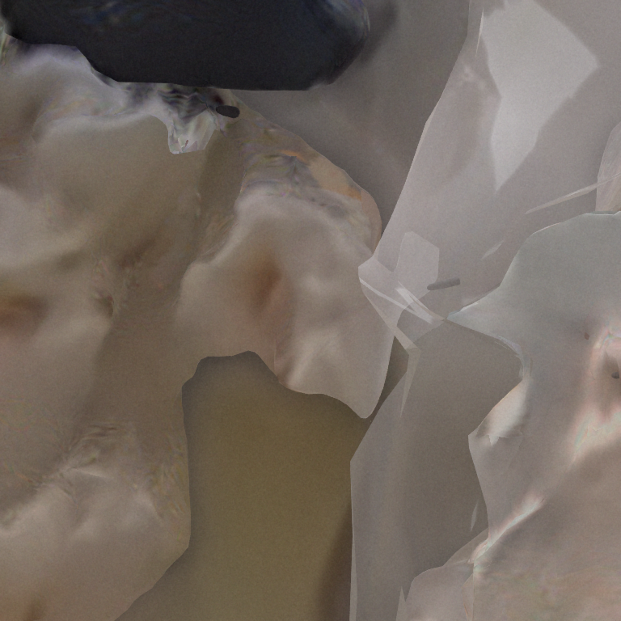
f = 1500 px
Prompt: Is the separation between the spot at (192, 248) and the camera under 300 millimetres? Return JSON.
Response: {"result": false}

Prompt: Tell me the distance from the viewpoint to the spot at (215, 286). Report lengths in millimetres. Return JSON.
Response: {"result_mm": 378}

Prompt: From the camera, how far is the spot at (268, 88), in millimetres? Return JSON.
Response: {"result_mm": 392}

